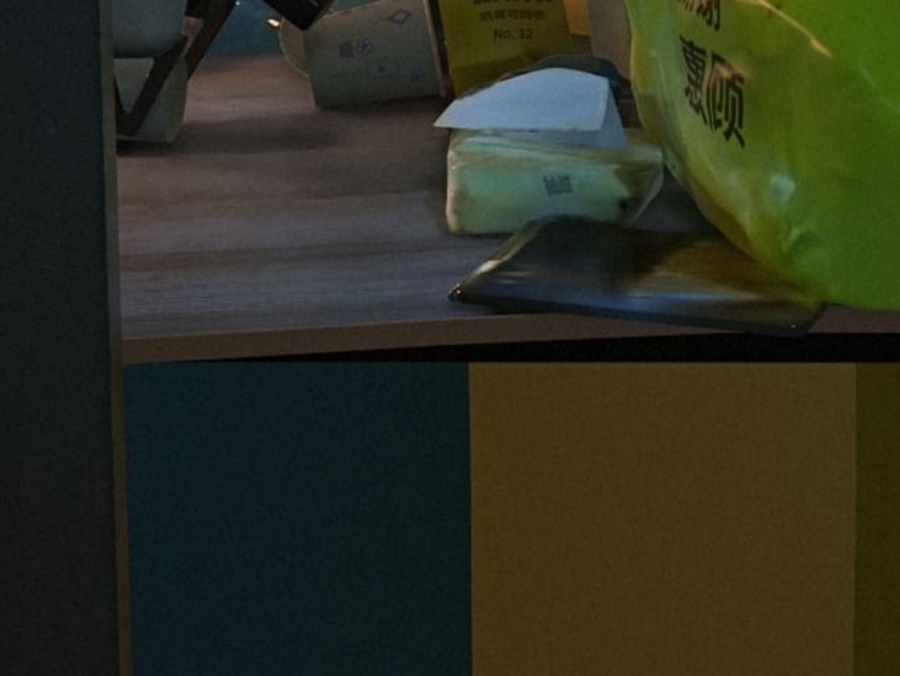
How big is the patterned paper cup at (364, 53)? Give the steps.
True size ≈ 8.4 cm
Endpoints: (307, 65), (436, 40)
Size in pixels = √((436 − 307)² + (65 − 40)²) = 131 px
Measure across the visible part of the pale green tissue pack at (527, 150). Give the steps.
True size ≈ 12.4 cm
Endpoints: (447, 154), (658, 145)
Size in pixels = √((658 − 447)² + (154 − 145)²) = 211 px
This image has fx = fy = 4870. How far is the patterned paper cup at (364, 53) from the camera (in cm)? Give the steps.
Depth = focal length × true size ÷ size in pixels = 4870 × 8.4 ÷ 131 = 312.3 cm
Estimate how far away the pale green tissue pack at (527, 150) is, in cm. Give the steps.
Depth = focal length × true size ÷ size in pixels = 4870 × 12.4 ÷ 211 = 286.2 cm
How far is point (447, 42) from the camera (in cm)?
304.7
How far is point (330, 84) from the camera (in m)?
3.097
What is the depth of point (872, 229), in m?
2.631
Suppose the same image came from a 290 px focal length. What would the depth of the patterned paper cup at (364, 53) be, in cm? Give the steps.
Depth = focal length × true size ÷ size in pixels = 290 × 8.4 ÷ 131 = 18.6 cm
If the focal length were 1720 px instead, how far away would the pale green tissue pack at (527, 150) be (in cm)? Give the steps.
Depth = focal length × true size ÷ size in pixels = 1720 × 12.4 ÷ 211 = 101.1 cm
